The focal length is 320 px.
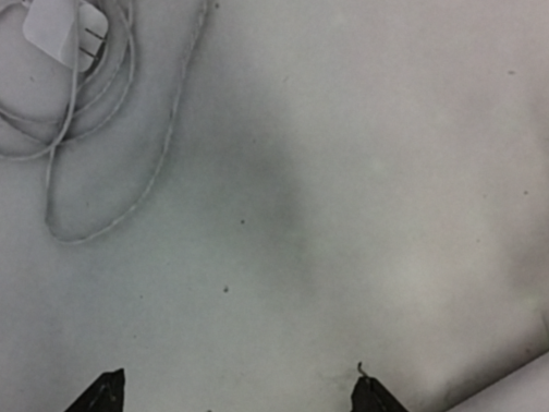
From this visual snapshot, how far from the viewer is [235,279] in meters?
0.215

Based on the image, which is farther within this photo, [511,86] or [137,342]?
[137,342]

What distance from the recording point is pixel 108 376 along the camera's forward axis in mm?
78

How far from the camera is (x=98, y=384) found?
7.7cm

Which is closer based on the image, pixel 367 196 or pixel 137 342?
pixel 367 196

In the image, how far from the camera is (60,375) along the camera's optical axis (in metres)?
0.235

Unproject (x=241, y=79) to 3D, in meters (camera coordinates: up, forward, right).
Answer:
(0.083, 0.208, -0.024)

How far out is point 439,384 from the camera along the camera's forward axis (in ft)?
0.670

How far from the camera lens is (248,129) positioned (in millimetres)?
209

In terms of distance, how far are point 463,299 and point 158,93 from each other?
227mm

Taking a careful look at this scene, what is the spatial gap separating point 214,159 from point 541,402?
210mm

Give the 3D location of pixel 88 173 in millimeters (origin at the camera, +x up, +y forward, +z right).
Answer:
(25, 224, -144)

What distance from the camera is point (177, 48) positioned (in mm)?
211

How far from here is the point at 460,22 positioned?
19.4 cm

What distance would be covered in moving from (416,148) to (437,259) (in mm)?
64

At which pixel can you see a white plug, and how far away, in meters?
[57, 12], 0.189 meters

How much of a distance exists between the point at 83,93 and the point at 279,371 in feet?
0.799
